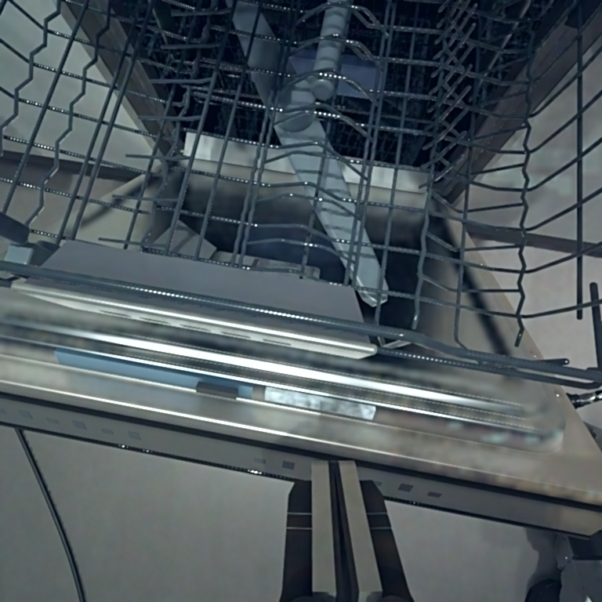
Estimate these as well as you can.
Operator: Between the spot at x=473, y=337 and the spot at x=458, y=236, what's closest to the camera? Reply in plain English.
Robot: When the spot at x=473, y=337 and the spot at x=458, y=236 are compared by distance to the camera, the closer is the spot at x=473, y=337.
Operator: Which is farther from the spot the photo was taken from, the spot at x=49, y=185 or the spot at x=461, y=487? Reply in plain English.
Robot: Seen from the camera, of the spot at x=49, y=185 and the spot at x=461, y=487 the further one is the spot at x=49, y=185.
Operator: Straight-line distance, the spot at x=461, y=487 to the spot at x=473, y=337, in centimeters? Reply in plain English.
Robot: Measured in 3D, the distance from the spot at x=461, y=487 to the spot at x=473, y=337 is 13.0 cm.
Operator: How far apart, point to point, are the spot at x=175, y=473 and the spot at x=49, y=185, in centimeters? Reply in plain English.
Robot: A string stretched from the spot at x=175, y=473 to the spot at x=49, y=185 would measure 77.9 cm.
